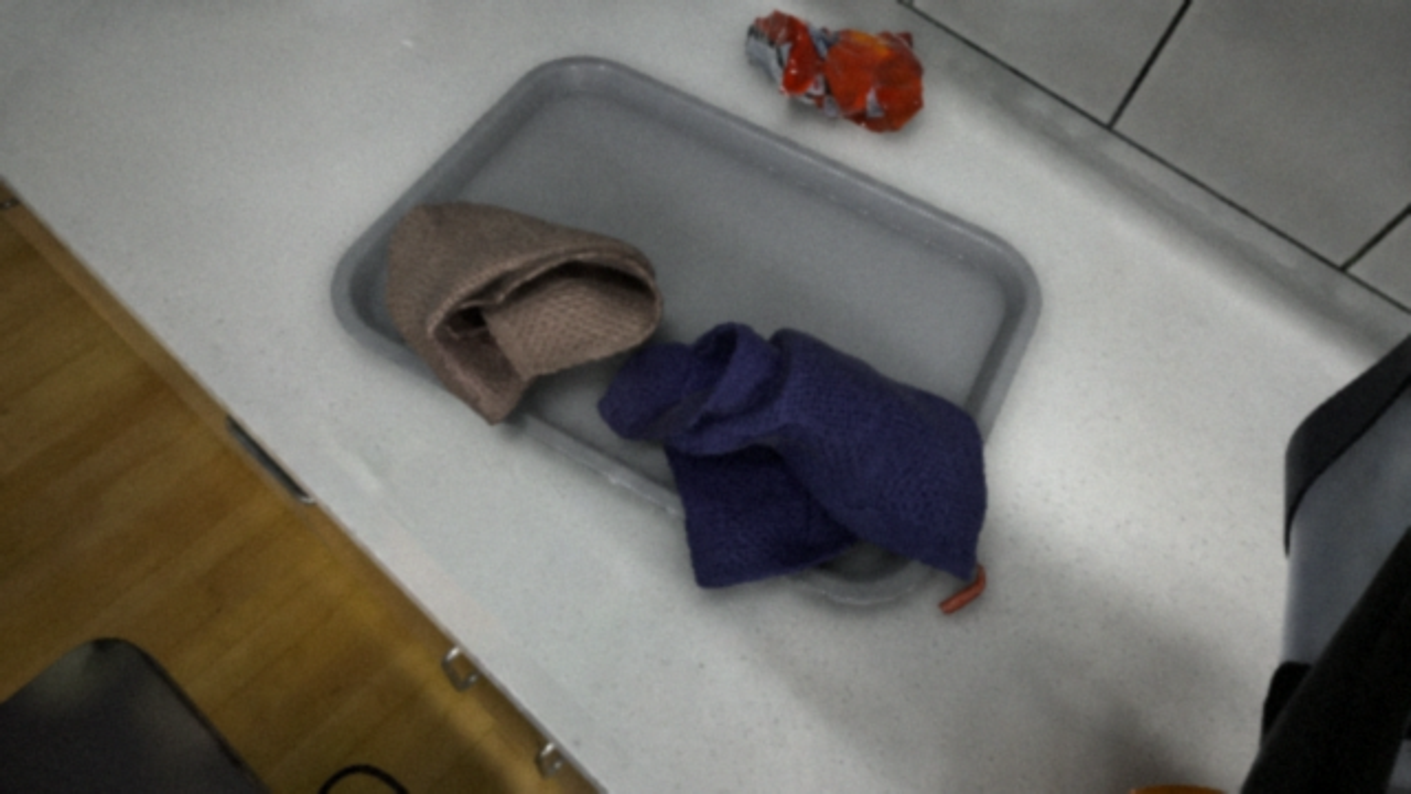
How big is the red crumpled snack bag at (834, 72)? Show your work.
Physical span ≈ 14.1 cm
Opposite edges: (747, 57), (923, 88)
Span in pixels = √((923 − 747)² + (88 − 57)²) = 179 px
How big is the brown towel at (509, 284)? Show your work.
Physical span ≈ 12.8 cm
Opposite edges: (408, 341), (599, 234)
Span in pixels = √((599 − 408)² + (341 − 234)²) = 219 px
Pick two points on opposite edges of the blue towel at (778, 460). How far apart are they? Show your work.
Physical span ≈ 18.9 cm
Opposite edges: (663, 449), (985, 481)
Span in pixels = √((985 − 663)² + (481 − 449)²) = 324 px
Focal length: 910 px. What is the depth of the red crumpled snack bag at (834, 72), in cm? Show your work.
Depth = focal length × physical span / span in pixels = 910 × 14.1 / 179 = 71.7 cm
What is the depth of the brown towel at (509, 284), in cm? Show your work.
Depth = focal length × physical span / span in pixels = 910 × 12.8 / 219 = 53.2 cm
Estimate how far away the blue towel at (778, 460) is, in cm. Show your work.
Depth = focal length × physical span / span in pixels = 910 × 18.9 / 324 = 53.1 cm
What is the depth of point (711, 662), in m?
0.494
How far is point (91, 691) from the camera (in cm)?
49.4
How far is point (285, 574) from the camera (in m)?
1.340
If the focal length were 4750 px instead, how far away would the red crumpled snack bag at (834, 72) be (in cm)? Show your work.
Depth = focal length × physical span / span in pixels = 4750 × 14.1 / 179 = 374.2 cm
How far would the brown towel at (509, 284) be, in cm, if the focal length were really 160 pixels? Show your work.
Depth = focal length × physical span / span in pixels = 160 × 12.8 / 219 = 9.4 cm
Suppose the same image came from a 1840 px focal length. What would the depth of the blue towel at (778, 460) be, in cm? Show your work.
Depth = focal length × physical span / span in pixels = 1840 × 18.9 / 324 = 107.3 cm
